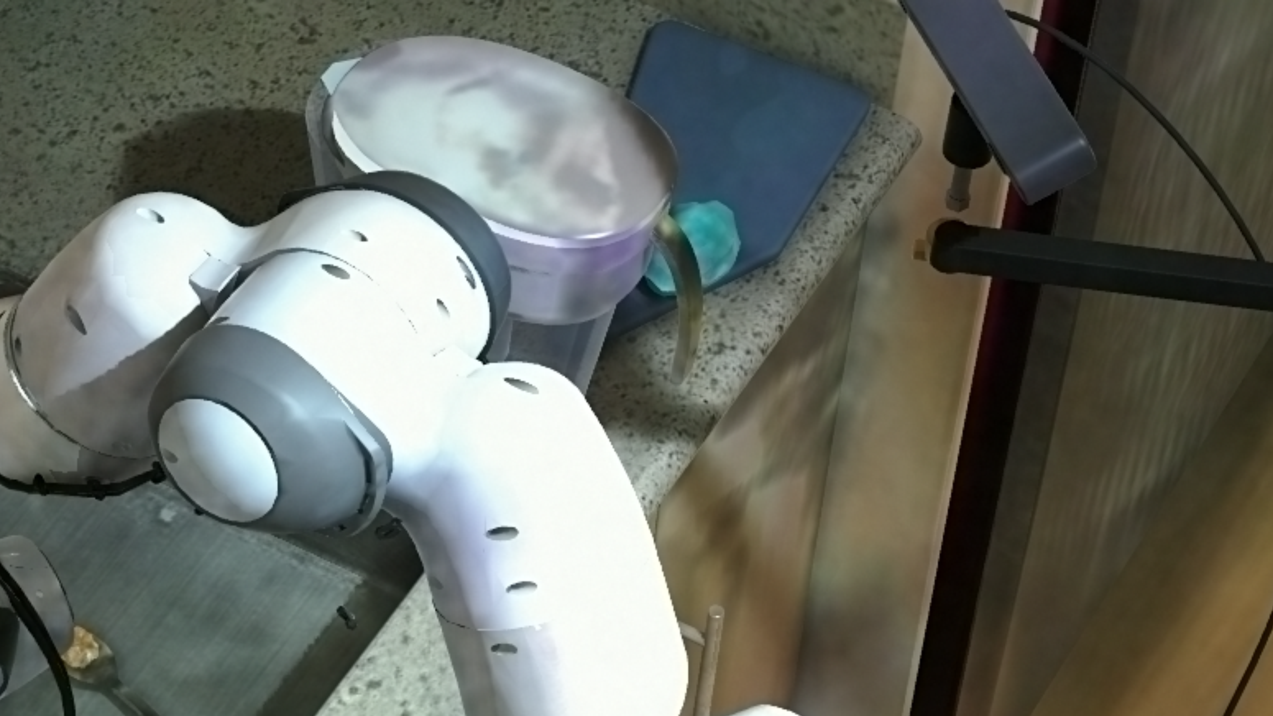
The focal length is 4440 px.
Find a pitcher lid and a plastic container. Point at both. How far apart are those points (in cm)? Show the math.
Pitcher lid: pixel (552, 151), depth ≈ 270.8 cm
Plastic container: pixel (567, 275), depth ≈ 270.1 cm
Offset across the image ≈ 7.6 cm
Depth offset = 270.8 - 270.1 = 0.7 cm
Straight-line distance = sqrt(offset across the image^2 + depth offset^2) = sqrt(7.6^2 + 0.7^2) = 7.6 cm
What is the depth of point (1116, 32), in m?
3.013
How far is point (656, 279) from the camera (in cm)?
295.3
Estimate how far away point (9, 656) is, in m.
2.419
